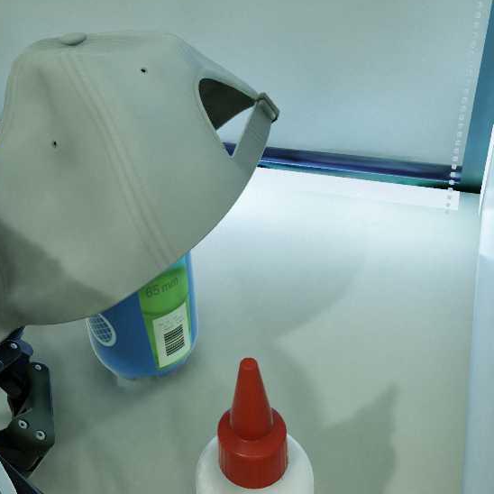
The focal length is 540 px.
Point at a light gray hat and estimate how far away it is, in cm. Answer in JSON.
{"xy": [81, 246], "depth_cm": 24.3}
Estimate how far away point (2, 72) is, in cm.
68.5
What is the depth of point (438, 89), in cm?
48.0
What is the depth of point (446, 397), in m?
0.33
